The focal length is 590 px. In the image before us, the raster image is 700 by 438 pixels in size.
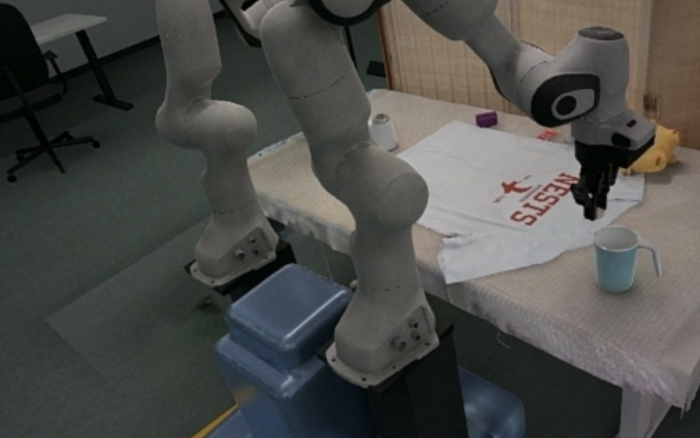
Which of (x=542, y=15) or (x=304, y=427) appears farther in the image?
(x=542, y=15)

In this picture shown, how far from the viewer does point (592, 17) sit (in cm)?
152.7

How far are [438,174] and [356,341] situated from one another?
69.5 centimetres

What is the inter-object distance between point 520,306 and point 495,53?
0.483 m

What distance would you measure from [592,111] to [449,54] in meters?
1.150

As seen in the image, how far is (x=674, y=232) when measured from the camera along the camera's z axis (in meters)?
1.199

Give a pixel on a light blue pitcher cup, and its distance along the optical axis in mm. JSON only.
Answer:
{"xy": [610, 244], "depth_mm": 1112}

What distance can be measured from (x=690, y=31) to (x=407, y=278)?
39.14 inches

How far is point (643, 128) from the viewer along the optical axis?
915 mm

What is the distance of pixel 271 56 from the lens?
2.576 feet

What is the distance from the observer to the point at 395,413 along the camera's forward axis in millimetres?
1185

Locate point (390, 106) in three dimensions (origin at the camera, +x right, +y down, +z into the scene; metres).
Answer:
(0.144, -0.393, 2.054)

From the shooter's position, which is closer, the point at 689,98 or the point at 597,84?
the point at 597,84

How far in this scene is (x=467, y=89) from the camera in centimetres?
202.6

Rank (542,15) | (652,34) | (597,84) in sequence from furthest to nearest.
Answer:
(542,15) → (652,34) → (597,84)

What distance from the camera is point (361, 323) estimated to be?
1034 mm

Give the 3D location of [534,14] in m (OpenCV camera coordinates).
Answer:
(0.541, -0.600, 1.705)

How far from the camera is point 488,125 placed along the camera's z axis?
176.6cm
